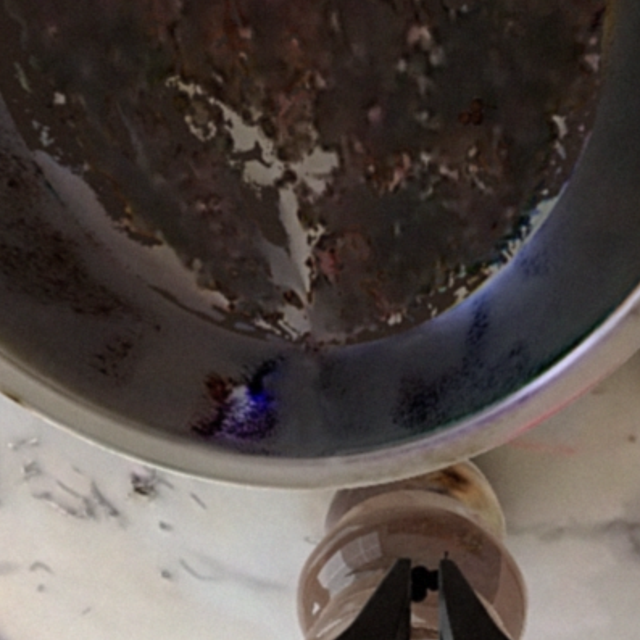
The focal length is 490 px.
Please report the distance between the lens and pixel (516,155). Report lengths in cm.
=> 18.9 cm
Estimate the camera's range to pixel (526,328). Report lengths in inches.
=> 6.3 in
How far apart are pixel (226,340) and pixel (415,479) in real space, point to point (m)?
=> 0.094 m
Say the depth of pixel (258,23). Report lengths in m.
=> 0.187 m
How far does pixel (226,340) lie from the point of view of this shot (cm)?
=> 21.2 cm
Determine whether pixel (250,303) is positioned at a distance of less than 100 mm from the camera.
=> no
